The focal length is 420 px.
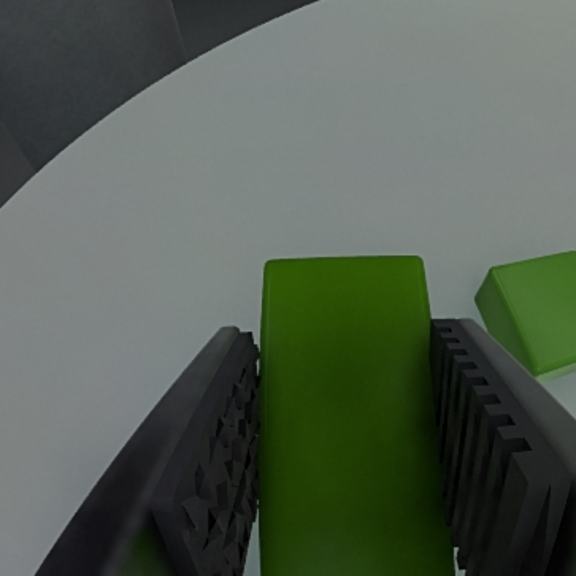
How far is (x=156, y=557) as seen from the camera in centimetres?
2.8

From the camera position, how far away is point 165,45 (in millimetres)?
299

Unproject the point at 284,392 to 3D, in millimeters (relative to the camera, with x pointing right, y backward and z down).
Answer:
(-1, -63, 16)

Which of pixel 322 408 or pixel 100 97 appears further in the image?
pixel 100 97

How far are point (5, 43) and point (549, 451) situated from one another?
1.104ft

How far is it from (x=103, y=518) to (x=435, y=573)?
0.046m

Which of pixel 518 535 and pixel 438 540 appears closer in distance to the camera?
pixel 518 535

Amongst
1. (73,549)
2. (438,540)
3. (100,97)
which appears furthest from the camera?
(100,97)

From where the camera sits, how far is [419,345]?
0.064 m

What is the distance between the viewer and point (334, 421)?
0.196ft

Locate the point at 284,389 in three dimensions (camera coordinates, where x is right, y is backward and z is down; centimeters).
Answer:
(-0.1, -6.3, 1.5)

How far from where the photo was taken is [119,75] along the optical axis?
0.276 meters

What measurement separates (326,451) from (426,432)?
0.015 meters

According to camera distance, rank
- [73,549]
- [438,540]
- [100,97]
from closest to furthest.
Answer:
[73,549]
[438,540]
[100,97]

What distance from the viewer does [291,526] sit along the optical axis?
5.3 cm

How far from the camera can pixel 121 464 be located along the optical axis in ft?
0.108

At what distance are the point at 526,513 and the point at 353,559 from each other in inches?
1.29

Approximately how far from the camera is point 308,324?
0.224 feet

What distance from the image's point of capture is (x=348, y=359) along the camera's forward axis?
0.064 metres

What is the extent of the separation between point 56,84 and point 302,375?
30.2 cm

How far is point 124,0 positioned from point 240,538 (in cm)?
32.5

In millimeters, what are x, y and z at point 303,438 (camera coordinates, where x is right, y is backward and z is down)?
(2, -59, 22)

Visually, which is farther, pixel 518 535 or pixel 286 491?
pixel 286 491
